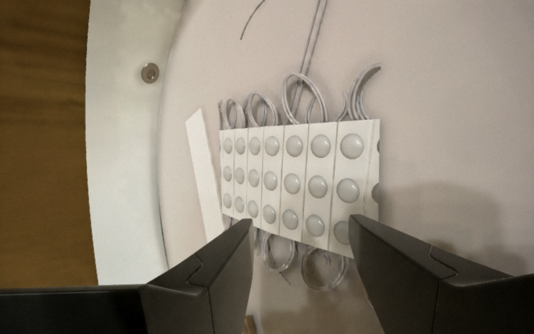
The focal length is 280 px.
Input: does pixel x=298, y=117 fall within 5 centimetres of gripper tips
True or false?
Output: false
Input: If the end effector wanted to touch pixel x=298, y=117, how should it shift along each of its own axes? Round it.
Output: Go 1 centimetre to the right, 3 centimetres up and 9 centimetres forward.
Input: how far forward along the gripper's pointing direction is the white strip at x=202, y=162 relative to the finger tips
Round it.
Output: The white strip at x=202, y=162 is 18 centimetres ahead.
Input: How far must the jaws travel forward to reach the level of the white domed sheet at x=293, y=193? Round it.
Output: Close to 8 centimetres.
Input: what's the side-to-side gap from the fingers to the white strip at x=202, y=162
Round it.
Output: From here, 8 centimetres to the left.
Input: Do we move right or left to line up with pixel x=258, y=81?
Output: Left!
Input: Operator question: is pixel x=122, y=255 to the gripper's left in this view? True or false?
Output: true
